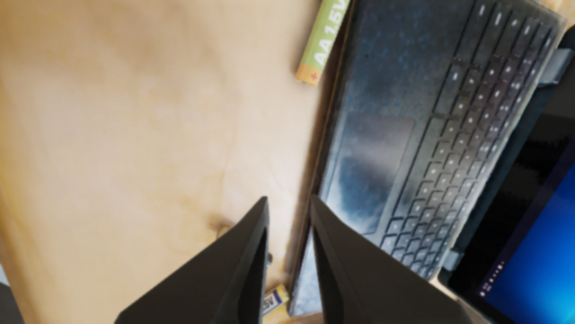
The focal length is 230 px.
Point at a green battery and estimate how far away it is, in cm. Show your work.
Position in the image: (317, 39)
Opposite edges: (310, 36), (333, 44)
Apparent size = √((333 - 310)² + (44 - 36)²) = 24 px
True size ≈ 1.4 cm
Distance = focal length · true size / apparent size = 230 · 1.4 / 24 = 13.4 cm
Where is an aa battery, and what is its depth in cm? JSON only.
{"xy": [274, 297], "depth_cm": 20.3}
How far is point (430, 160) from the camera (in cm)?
19.8
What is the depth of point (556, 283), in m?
0.209
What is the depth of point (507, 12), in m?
0.163
